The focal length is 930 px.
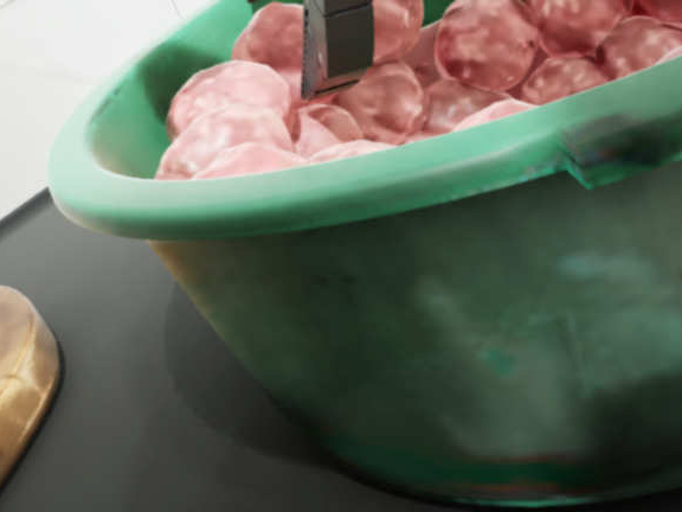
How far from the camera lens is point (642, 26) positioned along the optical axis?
1.739 ft

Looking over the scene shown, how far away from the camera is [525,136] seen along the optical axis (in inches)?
8.54

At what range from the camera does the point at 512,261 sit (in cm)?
26.0

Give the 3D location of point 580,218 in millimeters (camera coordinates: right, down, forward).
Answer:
(64, -10, 248)

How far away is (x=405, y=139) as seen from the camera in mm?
548

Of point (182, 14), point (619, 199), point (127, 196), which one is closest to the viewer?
point (619, 199)

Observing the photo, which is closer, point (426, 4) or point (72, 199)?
point (72, 199)

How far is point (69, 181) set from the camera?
339 mm

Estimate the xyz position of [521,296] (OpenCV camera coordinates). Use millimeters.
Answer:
(52, 12, 268)

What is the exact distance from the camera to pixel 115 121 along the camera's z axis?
1.449ft

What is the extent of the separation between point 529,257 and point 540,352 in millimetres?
39

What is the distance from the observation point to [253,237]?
287mm

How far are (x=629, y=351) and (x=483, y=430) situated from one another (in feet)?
0.20

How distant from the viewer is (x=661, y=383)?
0.945 ft

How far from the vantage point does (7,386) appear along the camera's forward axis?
0.51m

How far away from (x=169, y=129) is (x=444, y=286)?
0.805 ft

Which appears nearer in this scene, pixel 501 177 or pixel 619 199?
pixel 501 177

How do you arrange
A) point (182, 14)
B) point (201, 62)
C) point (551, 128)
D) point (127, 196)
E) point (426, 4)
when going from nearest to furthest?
point (551, 128), point (127, 196), point (201, 62), point (426, 4), point (182, 14)

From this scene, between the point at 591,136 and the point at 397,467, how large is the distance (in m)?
0.19

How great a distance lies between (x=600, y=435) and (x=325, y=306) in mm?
100

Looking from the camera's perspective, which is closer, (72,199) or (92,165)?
(72,199)

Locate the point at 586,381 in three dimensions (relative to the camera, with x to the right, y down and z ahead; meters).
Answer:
(0.076, 0.039, 0.288)

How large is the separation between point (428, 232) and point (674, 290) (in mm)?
73
